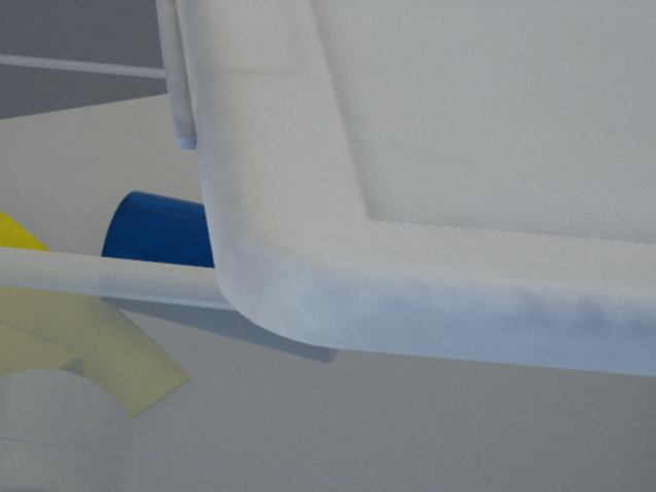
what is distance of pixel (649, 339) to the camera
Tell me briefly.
Approximately 15.8 in.
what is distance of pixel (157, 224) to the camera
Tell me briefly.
Approximately 23.9 in.
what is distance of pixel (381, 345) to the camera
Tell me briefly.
Approximately 15.6 in.
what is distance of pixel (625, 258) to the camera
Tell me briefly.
Approximately 16.2 in.
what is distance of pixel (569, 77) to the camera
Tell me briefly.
Approximately 19.0 in.
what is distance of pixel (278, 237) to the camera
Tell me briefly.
Approximately 15.6 in.
